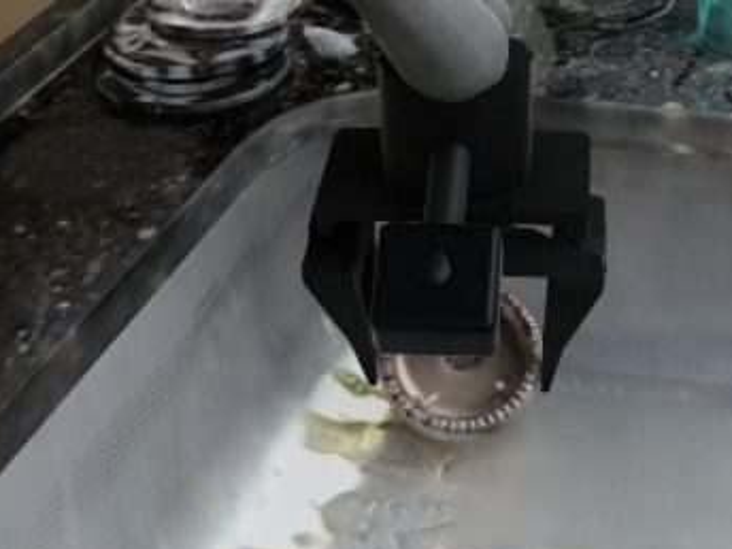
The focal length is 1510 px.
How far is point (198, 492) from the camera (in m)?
0.59
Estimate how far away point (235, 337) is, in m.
0.63
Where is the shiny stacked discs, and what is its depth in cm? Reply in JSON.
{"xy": [124, 43], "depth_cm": 66.7}
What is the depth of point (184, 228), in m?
0.57
